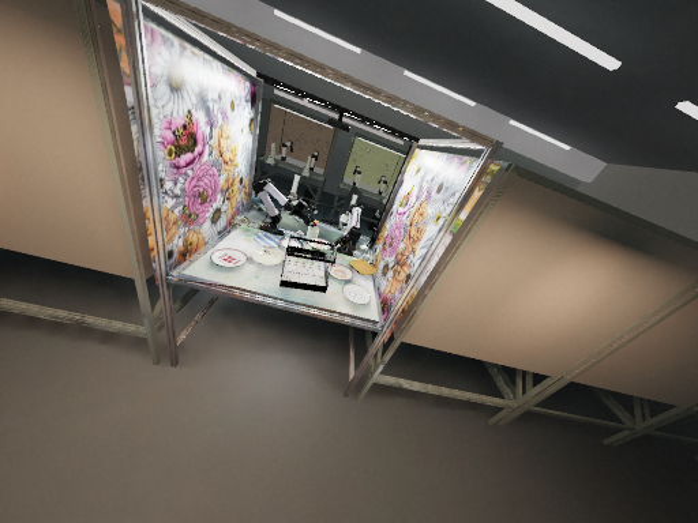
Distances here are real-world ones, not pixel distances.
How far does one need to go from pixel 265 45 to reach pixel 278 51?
0.041m

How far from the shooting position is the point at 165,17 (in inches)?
27.13

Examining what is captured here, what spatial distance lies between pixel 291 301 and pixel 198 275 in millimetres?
493

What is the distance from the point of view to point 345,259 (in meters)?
1.759

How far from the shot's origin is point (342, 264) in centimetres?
167.0

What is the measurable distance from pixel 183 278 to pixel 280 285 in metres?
0.463

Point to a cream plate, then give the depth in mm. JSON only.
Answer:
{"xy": [265, 254], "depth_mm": 1436}

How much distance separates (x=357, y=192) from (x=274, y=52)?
2.143 meters

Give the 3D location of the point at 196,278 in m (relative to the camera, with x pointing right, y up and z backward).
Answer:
(-0.781, -0.088, -1.081)

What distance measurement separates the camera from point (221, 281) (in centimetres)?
111.9

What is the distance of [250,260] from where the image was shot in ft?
4.387

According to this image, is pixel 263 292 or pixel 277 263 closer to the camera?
pixel 263 292

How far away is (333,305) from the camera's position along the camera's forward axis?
4.075 ft

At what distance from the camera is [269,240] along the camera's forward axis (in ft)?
5.269

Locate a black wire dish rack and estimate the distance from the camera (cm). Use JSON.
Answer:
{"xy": [308, 285], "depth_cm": 122.7}

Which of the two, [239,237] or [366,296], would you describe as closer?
[366,296]

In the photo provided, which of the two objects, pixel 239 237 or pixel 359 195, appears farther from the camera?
pixel 359 195

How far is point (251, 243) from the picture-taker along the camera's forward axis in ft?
4.952

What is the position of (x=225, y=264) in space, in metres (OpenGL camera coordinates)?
(-0.715, -0.020, -1.221)

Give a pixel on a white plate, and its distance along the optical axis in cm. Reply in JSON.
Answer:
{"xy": [357, 294], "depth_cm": 139.7}
